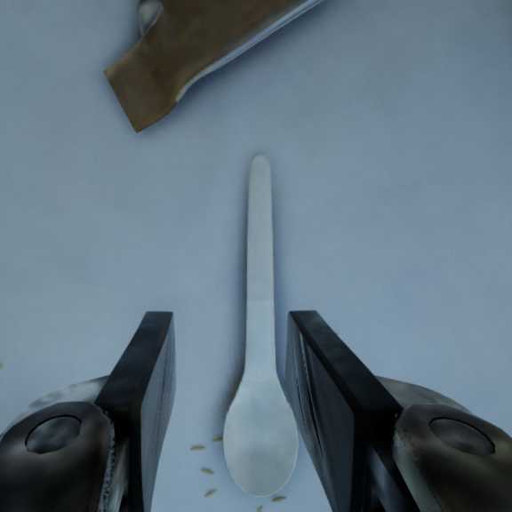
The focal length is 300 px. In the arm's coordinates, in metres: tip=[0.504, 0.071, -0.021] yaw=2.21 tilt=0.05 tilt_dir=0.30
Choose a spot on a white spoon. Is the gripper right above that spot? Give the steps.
White spoon: pixel (255, 422)
Spot straight below the gripper: (225, 285)
Error right in the picture ≈ 0.015 m
Error up in the picture ≈ -0.067 m
Picture right, in the arm's axes = (cos(yaw), sin(yaw)) = (cos(2.21), sin(2.21)) = (-0.597, 0.803)
Picture up, in the arm's axes = (-sin(yaw), cos(yaw)) = (-0.803, -0.597)
Move = error right × picture right + error up × picture up = 0.015 × (-0.597, 0.803) + (-0.067) × (-0.803, -0.597) = (0.045, 0.052) m
Goal = tip + move = (0.504, 0.071) + (0.045, 0.052) = (0.549, 0.123) m
Distance to move = √(0.045² + 0.052²) = 0.069 m
Lined up (within 0.02 m)? 0.069 ≥ 0.02, so no
